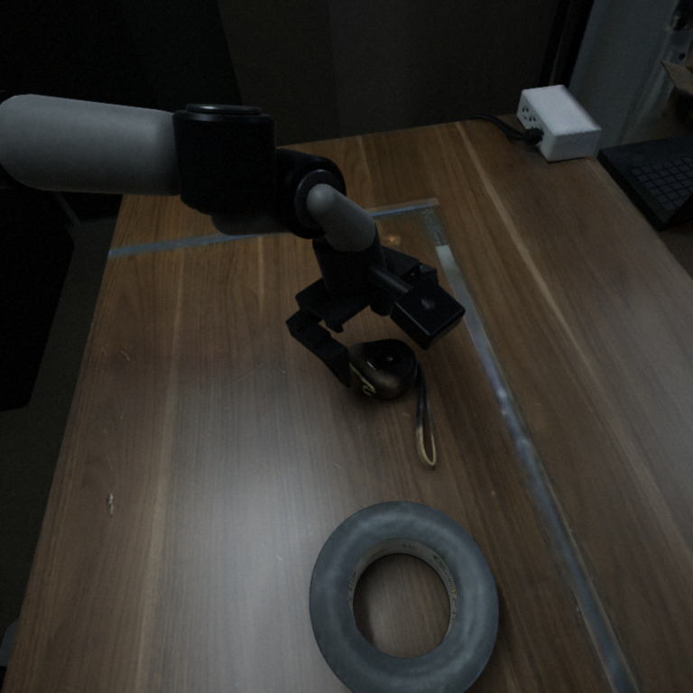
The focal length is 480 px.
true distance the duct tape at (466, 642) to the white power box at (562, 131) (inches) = 27
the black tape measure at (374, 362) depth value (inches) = 19
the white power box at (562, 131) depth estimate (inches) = 27
